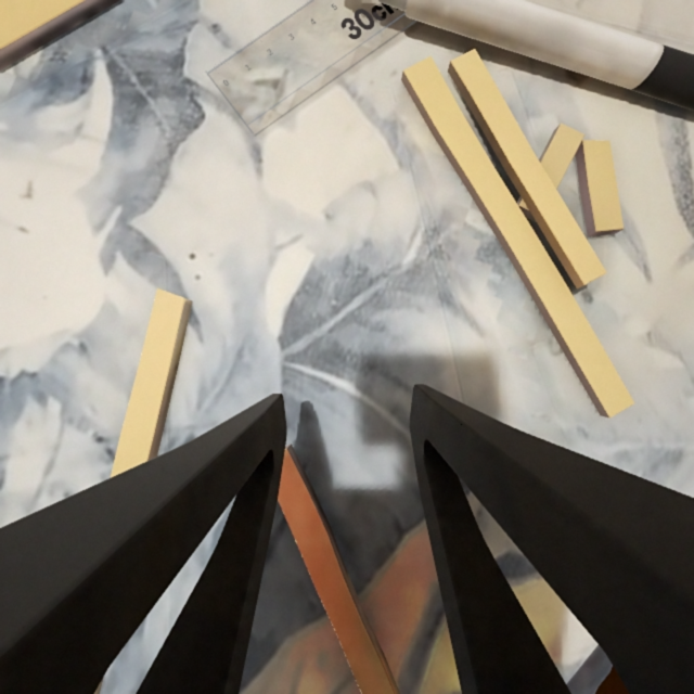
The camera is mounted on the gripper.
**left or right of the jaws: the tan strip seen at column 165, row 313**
Left

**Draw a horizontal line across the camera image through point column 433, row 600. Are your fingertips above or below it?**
Above

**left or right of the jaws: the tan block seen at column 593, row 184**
Right

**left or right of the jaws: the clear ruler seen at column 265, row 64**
Left

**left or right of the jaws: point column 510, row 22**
Right

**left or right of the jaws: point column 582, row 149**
Right

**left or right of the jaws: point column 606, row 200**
Right

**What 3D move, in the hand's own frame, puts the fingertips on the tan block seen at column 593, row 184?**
Right: 8.8 cm; up: 5.7 cm; forward: 5.5 cm

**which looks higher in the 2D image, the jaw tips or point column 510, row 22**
Point column 510, row 22

